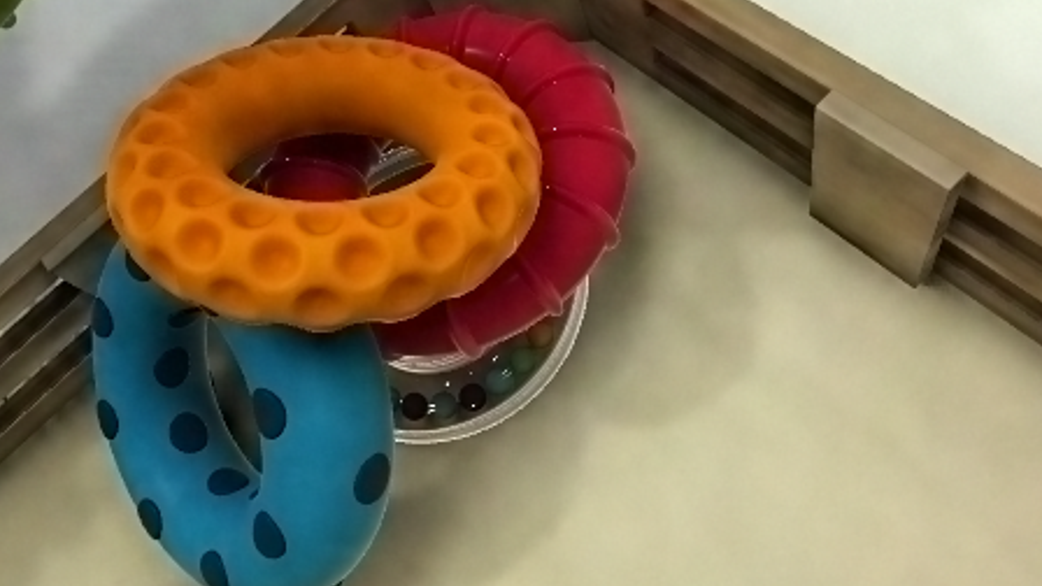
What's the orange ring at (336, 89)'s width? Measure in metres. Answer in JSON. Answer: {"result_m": 0.083}
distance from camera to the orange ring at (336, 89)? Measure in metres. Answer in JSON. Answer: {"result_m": 0.200}
